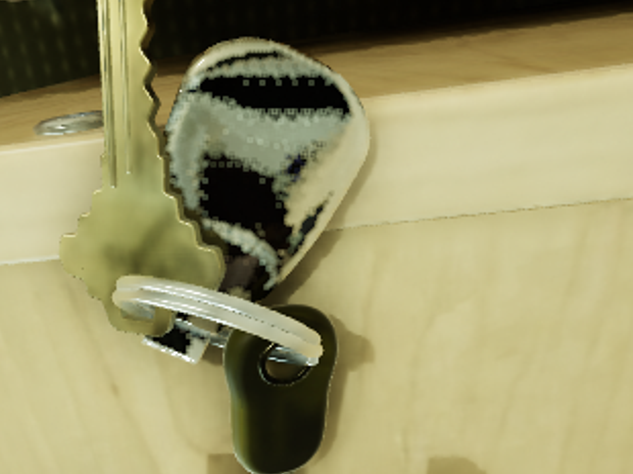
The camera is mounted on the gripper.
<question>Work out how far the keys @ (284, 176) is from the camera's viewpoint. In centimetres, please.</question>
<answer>8.1 centimetres</answer>
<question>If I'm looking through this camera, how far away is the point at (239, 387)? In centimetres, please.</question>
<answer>8.5 centimetres</answer>
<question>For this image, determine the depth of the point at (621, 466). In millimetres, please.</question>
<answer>111 millimetres</answer>
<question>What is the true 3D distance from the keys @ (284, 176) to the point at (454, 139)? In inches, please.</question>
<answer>1.0 inches</answer>
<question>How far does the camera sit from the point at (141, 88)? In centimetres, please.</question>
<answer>7.5 centimetres</answer>
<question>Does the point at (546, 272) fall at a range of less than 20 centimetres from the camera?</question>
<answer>Yes</answer>
